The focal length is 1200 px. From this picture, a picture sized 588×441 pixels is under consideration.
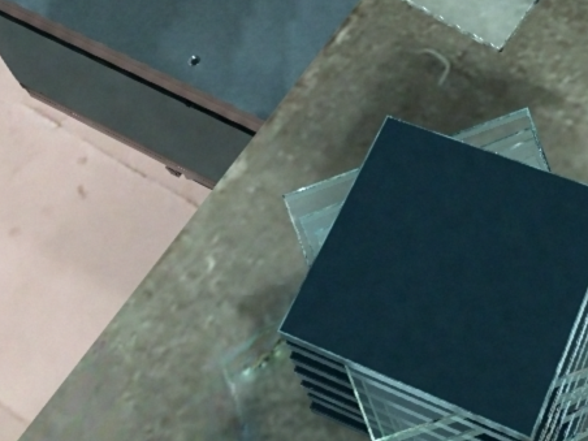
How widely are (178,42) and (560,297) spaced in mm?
625

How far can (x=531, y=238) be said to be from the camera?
358 millimetres

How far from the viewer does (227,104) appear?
894 mm

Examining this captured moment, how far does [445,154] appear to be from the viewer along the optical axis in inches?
14.90

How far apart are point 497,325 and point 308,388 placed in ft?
0.243

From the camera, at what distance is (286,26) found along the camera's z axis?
3.001 ft

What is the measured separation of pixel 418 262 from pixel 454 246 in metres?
0.012

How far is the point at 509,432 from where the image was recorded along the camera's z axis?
333mm

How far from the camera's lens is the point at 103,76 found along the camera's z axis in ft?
3.259

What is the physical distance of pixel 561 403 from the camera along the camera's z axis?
35.2 cm

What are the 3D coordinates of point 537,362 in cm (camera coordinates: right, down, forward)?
(6.9, 4.0, 33.9)

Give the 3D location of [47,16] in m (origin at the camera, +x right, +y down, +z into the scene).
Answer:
(-0.197, -0.163, 0.969)

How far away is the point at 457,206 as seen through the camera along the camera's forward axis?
369 millimetres

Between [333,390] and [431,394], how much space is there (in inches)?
1.93

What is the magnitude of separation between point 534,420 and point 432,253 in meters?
0.060

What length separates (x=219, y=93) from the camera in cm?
89.6

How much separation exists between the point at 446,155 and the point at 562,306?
6.3 cm

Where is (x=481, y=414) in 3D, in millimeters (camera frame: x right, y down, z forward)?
(52, 54, 335)
